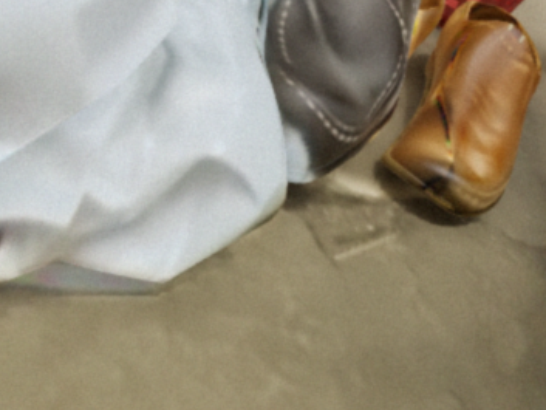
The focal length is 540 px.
<question>Tell me if the spot at pixel (237,192) is farther away than the tan slip-on shoe at (478,144). Yes or no?</question>
<answer>No</answer>
<question>Tell me if the spot at pixel (368,14) is farther away than the spot at pixel (139,257). Yes or no?</question>
<answer>Yes</answer>
<question>Tell me if the spot at pixel (375,99) is farther away than the spot at pixel (262,81). Yes or no?</question>
<answer>Yes</answer>
<question>Tell me if the spot at pixel (427,16) is farther away than the spot at pixel (404,150). Yes or no?</question>
<answer>Yes</answer>
